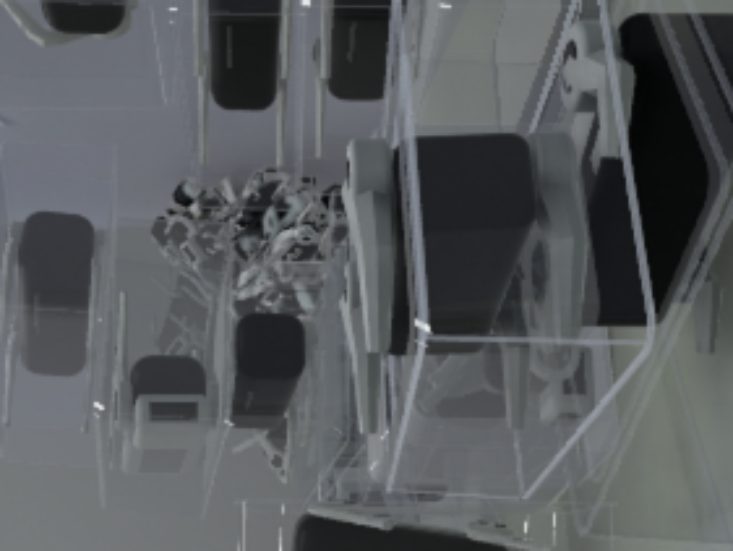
Prompt: So how far away from us is the spot at pixel x=397, y=338 in this picture? Round it.
Response: about 34 centimeters

Prompt: Any idea how far the spot at pixel x=382, y=189 is from the spot at pixel x=635, y=90? Round it.
Response: about 7 centimeters

Prompt: Straight-line distance, the spot at pixel x=656, y=61 to the spot at pixel x=682, y=139? Round it.
Response: about 3 centimeters

Prompt: What distance separates the spot at pixel x=374, y=199 from the camera? Round it.
Response: about 27 centimeters

Prompt: Taking depth into account, what's the distance between the spot at pixel x=637, y=113 and the spot at pixel x=374, y=199? Round it.
Response: about 8 centimeters

Prompt: Camera distance of the spot at pixel x=635, y=90? Round it.
Response: about 28 centimeters

Prompt: Does the gap between the lens and the spot at pixel x=682, y=139 exceed 60 centimeters? True or false?
Response: false

